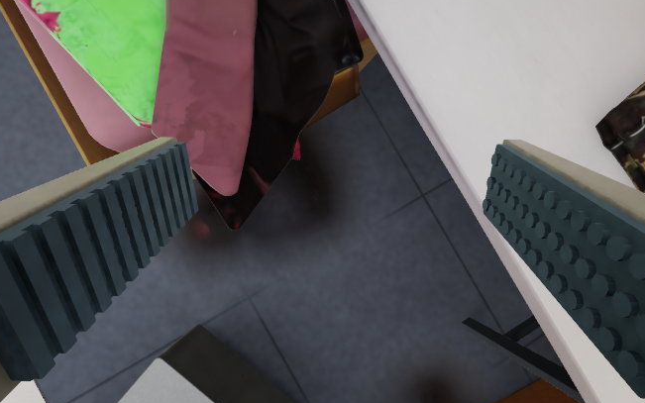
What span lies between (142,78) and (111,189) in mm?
317

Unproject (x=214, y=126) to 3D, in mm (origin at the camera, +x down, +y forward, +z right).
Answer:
(-67, 304, -95)

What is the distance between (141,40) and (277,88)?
0.432 ft

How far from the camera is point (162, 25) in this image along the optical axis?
1.064 feet

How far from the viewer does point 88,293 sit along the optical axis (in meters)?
0.055

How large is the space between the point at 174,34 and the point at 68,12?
11.8cm

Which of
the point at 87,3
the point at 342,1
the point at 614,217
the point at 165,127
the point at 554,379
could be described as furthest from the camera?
the point at 554,379

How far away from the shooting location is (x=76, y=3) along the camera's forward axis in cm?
32.8

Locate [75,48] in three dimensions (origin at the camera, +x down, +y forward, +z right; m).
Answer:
(-0.144, 0.328, -0.232)

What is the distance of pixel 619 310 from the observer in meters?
0.042

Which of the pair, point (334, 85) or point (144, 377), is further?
point (144, 377)

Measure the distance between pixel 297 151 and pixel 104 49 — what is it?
8.46 inches

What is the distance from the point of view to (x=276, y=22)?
0.326 metres

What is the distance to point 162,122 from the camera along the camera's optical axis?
30.6 centimetres

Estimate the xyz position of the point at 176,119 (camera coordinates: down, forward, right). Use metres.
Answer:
(-0.073, 0.305, -0.129)

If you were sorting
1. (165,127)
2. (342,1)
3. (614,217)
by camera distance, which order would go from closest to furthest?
(614,217), (165,127), (342,1)

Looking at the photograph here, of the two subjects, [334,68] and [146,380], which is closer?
[334,68]

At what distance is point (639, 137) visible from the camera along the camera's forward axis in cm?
32.3

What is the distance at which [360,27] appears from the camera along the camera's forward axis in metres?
0.496

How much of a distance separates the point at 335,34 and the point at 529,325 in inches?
31.96

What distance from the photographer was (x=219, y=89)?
300 mm

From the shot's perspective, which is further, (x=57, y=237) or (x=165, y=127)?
(x=165, y=127)

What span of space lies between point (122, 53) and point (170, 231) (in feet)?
1.061
